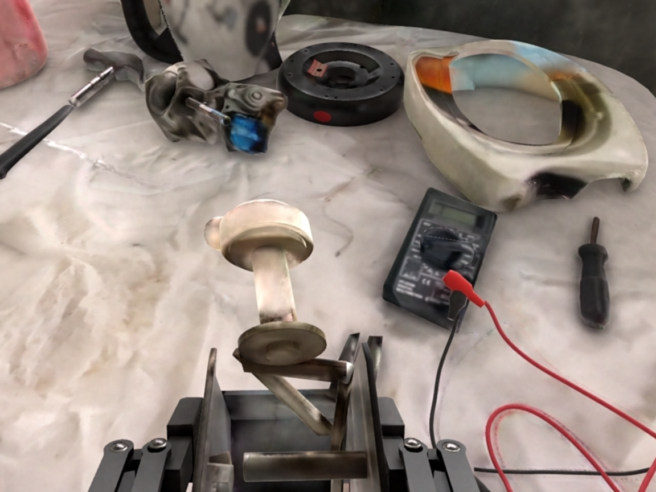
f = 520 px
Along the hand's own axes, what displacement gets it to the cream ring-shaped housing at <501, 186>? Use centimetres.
20 centimeters to the right, 5 centimeters up and 34 centimeters forward.
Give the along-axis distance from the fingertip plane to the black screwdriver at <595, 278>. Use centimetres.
About 27 centimeters.
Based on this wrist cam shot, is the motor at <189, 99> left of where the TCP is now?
Yes.
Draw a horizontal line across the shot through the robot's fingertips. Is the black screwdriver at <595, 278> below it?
No.
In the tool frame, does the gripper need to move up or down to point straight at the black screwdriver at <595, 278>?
Down.
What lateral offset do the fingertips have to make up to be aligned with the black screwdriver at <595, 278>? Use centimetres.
25 centimeters to the right.
